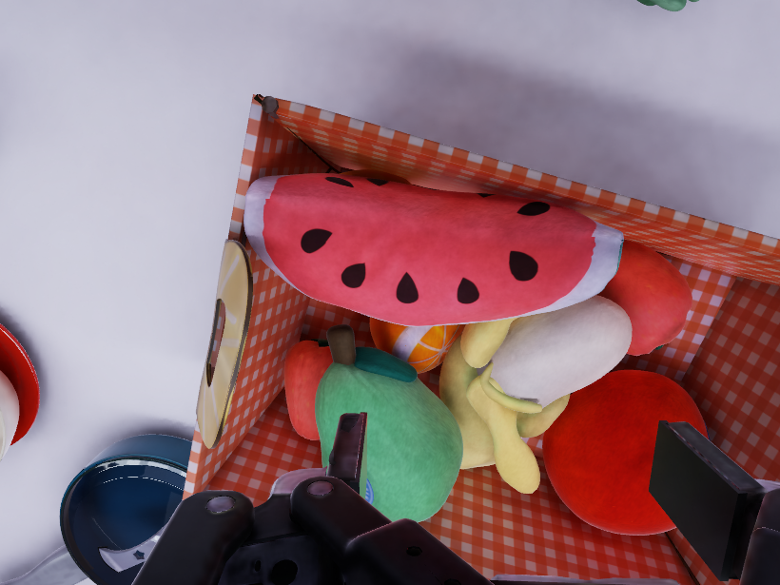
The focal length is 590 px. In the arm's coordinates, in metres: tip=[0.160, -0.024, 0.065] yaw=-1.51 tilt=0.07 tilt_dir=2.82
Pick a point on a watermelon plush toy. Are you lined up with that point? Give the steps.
Watermelon plush toy: pixel (436, 260)
Going straight down, the gripper lands at: (465, 311)
Offset right in the picture ≈ -0.018 m
Offset up in the picture ≈ 0.037 m
Picture right, in the arm's axes = (cos(yaw), sin(yaw)) = (cos(-1.51), sin(-1.51)) = (0.061, -0.998)
Picture up, in the arm's axes = (-sin(yaw), cos(yaw)) = (0.998, 0.061)
Move = offset right * picture right + offset up * picture up = -0.018 * (0.061, -0.998) + 0.037 * (0.998, 0.061) = (0.036, 0.020) m
Target = tip + move = (0.160, -0.024) + (0.036, 0.020) = (0.196, -0.004) m
Length of the move = sqrt(0.036^2 + 0.020^2) = 0.041 m
Lined up (within 0.02 m)? 0.041 >= 0.02, so no
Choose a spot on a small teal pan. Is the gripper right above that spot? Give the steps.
Small teal pan: pixel (46, 575)
Going straight down, the gripper lands at: (465, 311)
Offset right in the picture ≈ -0.255 m
Offset up in the picture ≈ -0.187 m
Picture right, in the arm's axes = (cos(yaw), sin(yaw)) = (cos(-1.51), sin(-1.51)) = (0.061, -0.998)
Picture up, in the arm's axes = (-sin(yaw), cos(yaw)) = (0.998, 0.061)
Move = offset right * picture right + offset up * picture up = -0.255 * (0.061, -0.998) + (-0.187) * (0.998, 0.061) = (-0.202, 0.243) m
Target = tip + move = (0.160, -0.024) + (-0.202, 0.243) = (-0.042, 0.219) m
Length of the move = sqrt((-0.202)^2 + 0.243^2) = 0.316 m
Lined up (within 0.02 m)? 0.316 >= 0.02, so no
